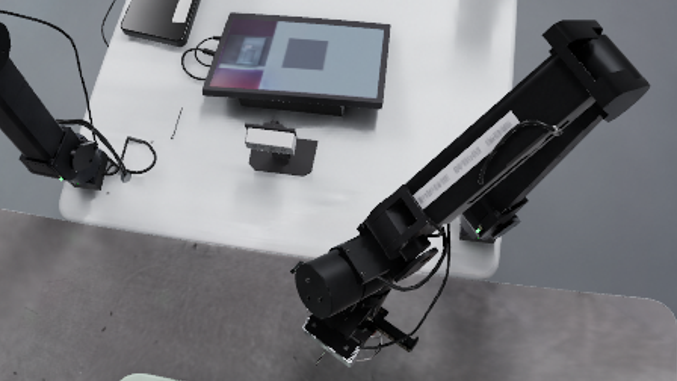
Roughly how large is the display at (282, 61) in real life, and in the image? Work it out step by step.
Real span ≈ 27.3 cm
Edges: (214, 55), (386, 72)
Span in the image = √((386 - 214)² + (72 - 55)²) = 173 px
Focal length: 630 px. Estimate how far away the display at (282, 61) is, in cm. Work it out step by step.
Distance = focal length · real span / span in the image = 630 · 27.3 / 173 = 99.4 cm
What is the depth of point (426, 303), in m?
0.883
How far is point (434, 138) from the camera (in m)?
0.961
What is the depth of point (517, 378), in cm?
85.3
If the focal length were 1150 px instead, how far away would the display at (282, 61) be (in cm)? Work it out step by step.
Distance = focal length · real span / span in the image = 1150 · 27.3 / 173 = 181.5 cm
